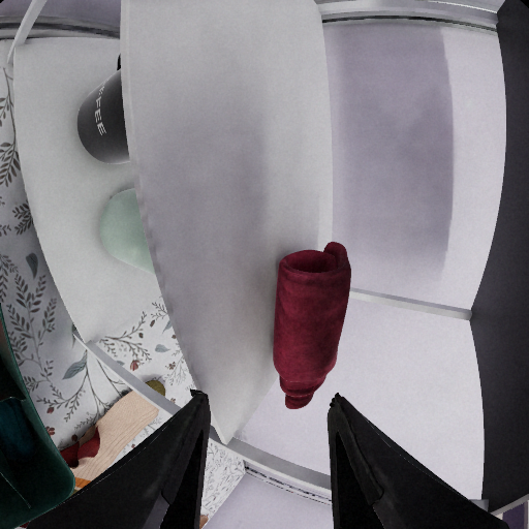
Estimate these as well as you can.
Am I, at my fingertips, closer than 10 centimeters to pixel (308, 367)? Yes.
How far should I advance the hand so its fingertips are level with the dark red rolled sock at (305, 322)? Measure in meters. 0.042 meters.
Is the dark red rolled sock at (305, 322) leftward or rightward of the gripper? Right.
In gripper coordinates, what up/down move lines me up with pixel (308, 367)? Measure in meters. 0.015 meters down.
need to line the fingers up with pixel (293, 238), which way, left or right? Right.
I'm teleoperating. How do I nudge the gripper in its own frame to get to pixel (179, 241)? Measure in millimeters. 28 millimeters to the left; 63 millimeters up; 10 millimeters forward.
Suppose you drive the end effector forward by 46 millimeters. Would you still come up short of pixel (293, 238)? Yes.
